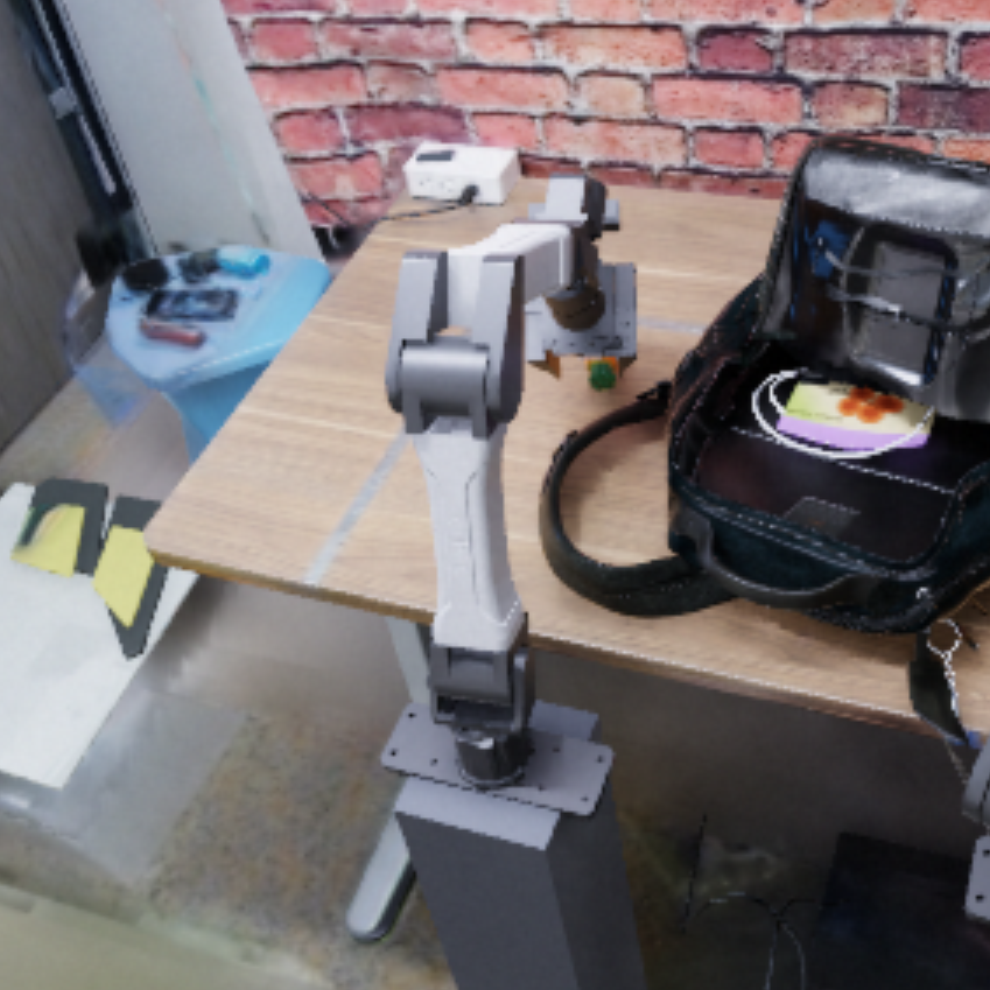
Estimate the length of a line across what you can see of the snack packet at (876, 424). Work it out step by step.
Actual size ≈ 13.6 cm
Edge pixels: (790, 400), (926, 438)
Size in pixels = √((926 − 790)² + (438 − 400)²) = 141 px
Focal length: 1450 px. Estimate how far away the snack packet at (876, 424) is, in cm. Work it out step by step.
Depth = focal length × actual size ÷ size in pixels = 1450 × 13.6 ÷ 141 = 139.9 cm
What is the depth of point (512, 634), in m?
1.172
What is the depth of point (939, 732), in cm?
124.1
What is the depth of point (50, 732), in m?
2.257
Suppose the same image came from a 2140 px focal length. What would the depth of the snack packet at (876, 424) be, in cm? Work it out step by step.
Depth = focal length × actual size ÷ size in pixels = 2140 × 13.6 ÷ 141 = 206.4 cm
